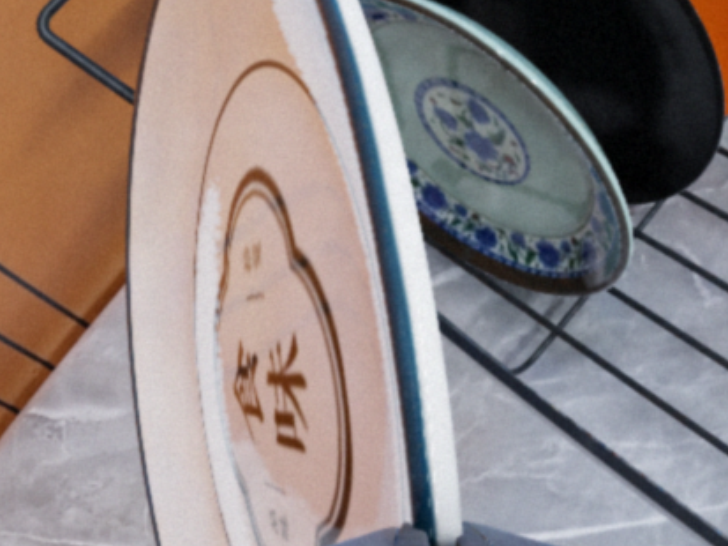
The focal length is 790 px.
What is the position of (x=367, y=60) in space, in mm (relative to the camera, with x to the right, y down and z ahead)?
(0, -18, 64)

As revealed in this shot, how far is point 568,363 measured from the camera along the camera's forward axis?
0.311 metres

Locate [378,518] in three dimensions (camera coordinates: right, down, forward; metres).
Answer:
(0.001, 0.031, 0.097)

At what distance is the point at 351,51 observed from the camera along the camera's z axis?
6.4 cm

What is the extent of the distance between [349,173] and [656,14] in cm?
19.1

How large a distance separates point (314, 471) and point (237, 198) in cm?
5.7

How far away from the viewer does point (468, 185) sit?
31.7 centimetres

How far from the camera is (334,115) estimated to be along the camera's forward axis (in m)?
0.095

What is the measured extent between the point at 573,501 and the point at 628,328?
74 mm

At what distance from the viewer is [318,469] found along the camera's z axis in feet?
0.382

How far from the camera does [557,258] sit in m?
0.300

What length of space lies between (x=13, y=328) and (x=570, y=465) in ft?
1.063

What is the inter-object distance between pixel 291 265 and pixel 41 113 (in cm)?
31.9

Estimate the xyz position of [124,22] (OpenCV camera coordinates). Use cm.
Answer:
(-13.0, -13.1, 39.2)

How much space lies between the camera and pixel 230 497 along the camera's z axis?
17.3cm

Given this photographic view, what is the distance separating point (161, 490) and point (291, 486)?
91 mm

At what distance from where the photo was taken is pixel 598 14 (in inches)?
10.44

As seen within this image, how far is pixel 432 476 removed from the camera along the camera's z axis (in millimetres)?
56
